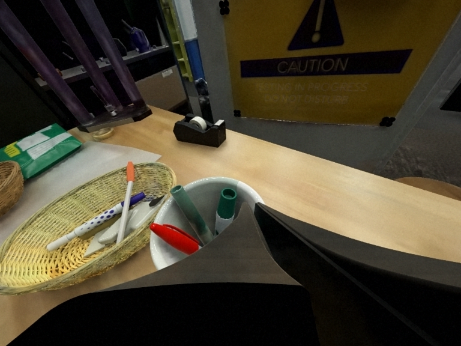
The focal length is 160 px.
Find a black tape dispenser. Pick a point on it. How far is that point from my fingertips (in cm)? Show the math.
Where the fingertips would meet: pixel (250, 207), depth ≈ 10.2 cm
Black tape dispenser: pixel (215, 137), depth ≈ 39.4 cm
Forward = object depth − fingertip depth = 39.4 − 10.2 = 29.2 cm
Right of the fingertips ≈ -4.9 cm
Down from the fingertips ≈ -11.0 cm
Total distance = √(forward² + right² + down²) = √(29.2² + (-4.9)² + (-11.0)²) = 31.6 cm
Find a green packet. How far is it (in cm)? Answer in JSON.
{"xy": [41, 155], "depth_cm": 41.8}
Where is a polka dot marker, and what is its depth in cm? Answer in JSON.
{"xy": [93, 223], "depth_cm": 25.5}
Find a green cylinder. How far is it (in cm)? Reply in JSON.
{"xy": [185, 202], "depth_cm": 13.8}
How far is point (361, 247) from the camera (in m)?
0.03
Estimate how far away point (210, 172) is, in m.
0.35
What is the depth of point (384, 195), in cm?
26.7
